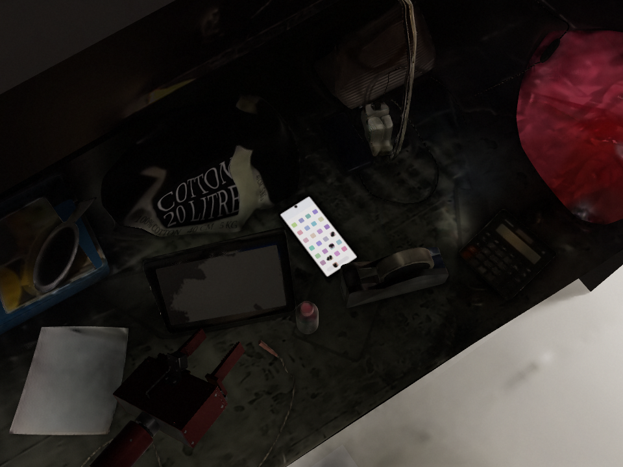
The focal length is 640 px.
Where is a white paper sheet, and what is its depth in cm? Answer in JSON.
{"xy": [91, 370], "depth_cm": 117.5}
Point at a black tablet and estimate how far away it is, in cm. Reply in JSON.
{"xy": [185, 292], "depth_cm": 114.9}
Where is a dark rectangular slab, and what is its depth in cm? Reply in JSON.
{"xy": [348, 143], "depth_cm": 132.1}
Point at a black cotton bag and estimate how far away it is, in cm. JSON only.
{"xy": [199, 172], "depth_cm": 119.4}
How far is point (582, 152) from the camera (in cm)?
118.9
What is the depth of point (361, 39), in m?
1.258
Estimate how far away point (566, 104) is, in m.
1.298
